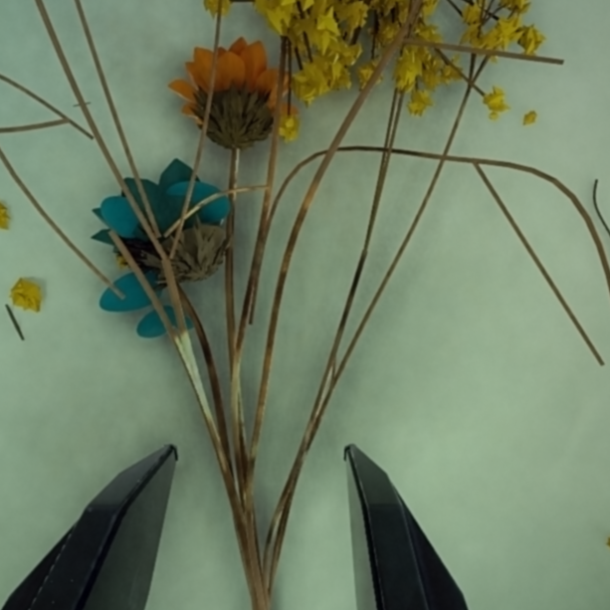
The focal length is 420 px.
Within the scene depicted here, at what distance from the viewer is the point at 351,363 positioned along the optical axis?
0.132 meters

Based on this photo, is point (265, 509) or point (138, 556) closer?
point (138, 556)

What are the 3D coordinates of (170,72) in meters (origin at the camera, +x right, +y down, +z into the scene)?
(-0.039, -0.068, 0.123)

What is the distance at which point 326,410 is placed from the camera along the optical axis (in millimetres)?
131

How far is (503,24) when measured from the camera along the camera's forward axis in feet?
0.328

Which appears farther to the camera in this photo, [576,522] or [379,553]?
[576,522]

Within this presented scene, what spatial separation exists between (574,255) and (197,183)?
12.4 cm

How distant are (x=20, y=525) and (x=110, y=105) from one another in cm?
11.8

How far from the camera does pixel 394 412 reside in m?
0.134

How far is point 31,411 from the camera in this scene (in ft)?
0.392

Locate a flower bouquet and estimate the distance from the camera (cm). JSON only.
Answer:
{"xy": [248, 94], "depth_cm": 10.1}

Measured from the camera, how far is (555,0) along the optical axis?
13.9 centimetres

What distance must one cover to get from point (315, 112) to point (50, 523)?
0.474ft

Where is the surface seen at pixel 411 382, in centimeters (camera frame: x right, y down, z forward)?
(3.4, 2.5, 13.4)

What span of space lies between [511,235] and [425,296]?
0.117 ft

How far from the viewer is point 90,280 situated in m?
0.121

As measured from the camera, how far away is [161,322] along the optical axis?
0.115 metres

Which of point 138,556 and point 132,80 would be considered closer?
point 138,556
